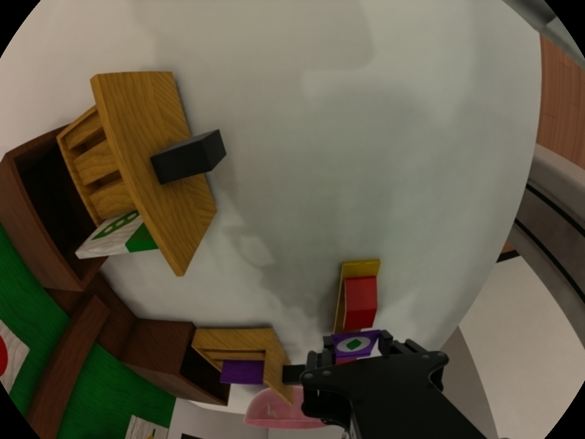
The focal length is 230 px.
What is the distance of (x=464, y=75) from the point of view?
88mm

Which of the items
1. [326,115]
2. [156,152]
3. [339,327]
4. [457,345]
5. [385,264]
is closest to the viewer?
[156,152]

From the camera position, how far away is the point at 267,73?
97mm

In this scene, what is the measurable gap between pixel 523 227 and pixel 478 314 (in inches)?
37.24

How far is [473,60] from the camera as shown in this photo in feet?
0.266

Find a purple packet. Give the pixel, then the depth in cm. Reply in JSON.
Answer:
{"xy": [343, 343], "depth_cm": 17.4}

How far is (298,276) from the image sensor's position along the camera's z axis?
170 millimetres

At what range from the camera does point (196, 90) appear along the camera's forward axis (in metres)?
0.100

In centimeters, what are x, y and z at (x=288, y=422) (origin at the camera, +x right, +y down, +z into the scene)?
(-0.8, 38.4, 31.7)

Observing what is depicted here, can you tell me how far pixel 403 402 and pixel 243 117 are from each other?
0.511 feet

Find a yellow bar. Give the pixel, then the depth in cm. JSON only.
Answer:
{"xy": [361, 308], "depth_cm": 15.5}

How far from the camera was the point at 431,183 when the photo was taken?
0.126 m

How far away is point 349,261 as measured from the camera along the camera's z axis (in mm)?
159

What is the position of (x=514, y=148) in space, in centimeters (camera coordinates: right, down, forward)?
(16.2, -5.2, 10.6)

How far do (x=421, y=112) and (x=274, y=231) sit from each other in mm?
115

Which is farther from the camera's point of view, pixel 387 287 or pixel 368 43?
pixel 387 287

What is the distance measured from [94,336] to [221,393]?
0.181 metres

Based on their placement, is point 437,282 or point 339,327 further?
point 339,327

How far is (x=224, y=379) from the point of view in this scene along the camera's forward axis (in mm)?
194
